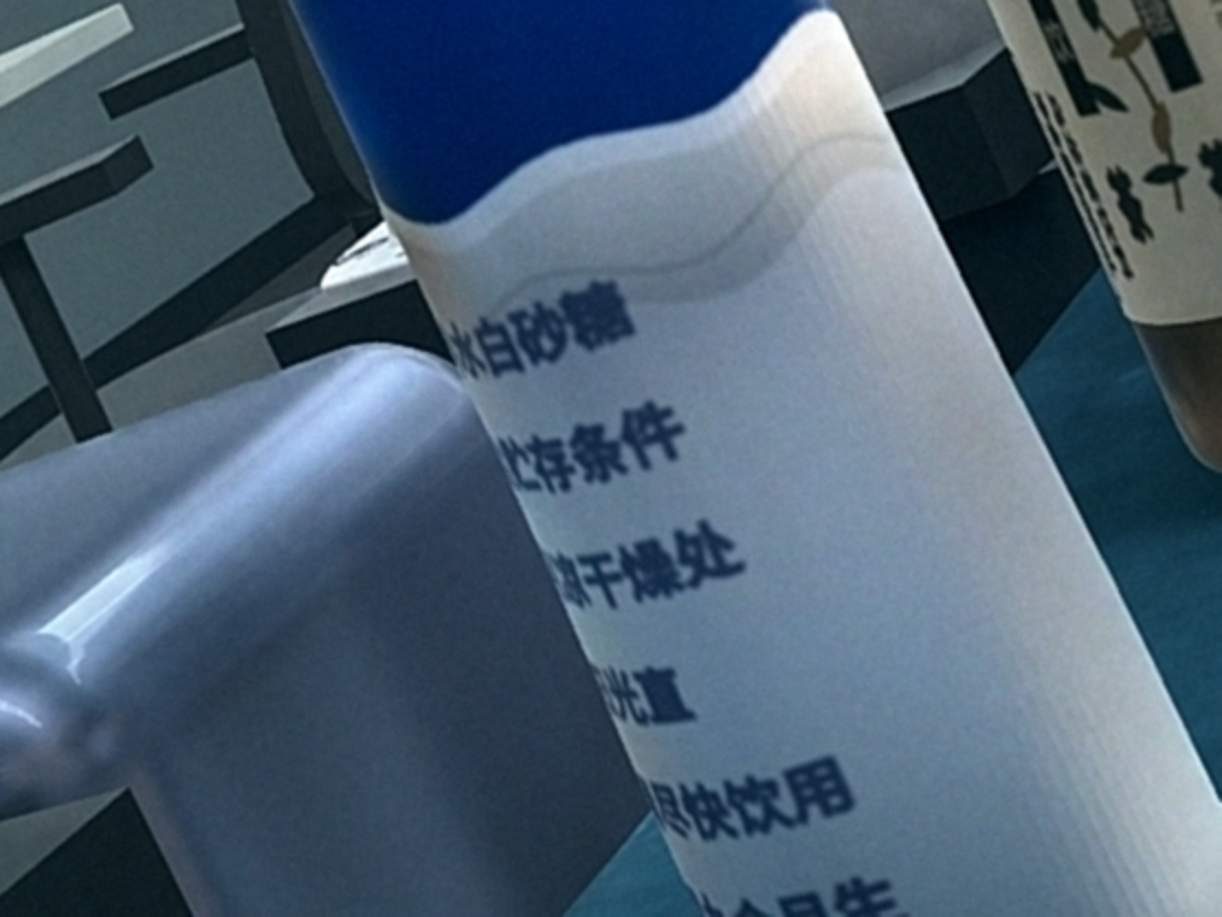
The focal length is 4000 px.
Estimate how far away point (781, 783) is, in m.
0.368
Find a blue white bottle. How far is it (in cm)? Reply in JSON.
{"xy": [743, 319], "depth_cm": 36.0}
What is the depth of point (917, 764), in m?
0.365
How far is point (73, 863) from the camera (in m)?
0.586
